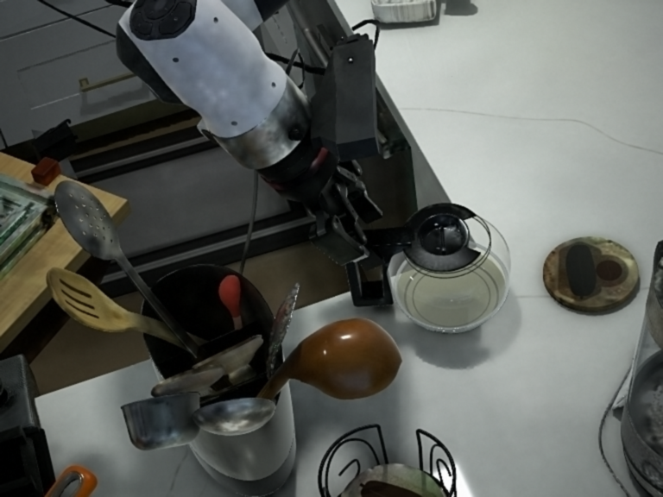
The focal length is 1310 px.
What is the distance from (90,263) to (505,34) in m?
0.653

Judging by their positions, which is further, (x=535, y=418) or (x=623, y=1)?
(x=623, y=1)

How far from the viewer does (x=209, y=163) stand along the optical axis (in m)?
2.913

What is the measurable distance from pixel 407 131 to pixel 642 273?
0.355 metres

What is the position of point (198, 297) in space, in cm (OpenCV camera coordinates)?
(-13.4, 4.9, 131.2)

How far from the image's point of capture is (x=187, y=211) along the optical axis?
2.819 meters

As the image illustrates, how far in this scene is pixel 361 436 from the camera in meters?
1.289

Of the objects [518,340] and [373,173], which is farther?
[373,173]

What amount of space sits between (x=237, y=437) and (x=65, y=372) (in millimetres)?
1485

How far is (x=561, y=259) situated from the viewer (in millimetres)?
1398

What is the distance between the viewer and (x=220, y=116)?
1161 mm

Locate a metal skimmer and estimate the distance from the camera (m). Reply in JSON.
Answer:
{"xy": [74, 229], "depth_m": 1.156}

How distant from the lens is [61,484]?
1071 millimetres

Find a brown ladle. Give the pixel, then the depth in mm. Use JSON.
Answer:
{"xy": [361, 367], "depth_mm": 1082}

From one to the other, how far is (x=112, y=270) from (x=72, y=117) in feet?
1.207

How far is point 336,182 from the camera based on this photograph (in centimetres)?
127.8

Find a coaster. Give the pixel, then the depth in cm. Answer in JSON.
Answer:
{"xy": [602, 269], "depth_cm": 138.2}

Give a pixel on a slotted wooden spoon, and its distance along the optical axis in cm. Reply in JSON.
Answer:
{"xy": [60, 285], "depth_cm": 111.5}

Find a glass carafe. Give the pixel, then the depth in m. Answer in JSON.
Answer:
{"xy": [468, 281], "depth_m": 1.300}

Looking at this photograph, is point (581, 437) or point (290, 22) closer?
point (581, 437)

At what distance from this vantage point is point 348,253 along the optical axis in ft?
4.118

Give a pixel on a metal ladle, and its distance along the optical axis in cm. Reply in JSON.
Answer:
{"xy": [153, 434], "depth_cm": 104.8}

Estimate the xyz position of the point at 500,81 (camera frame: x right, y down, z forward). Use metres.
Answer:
(0.209, -0.206, 1.615)
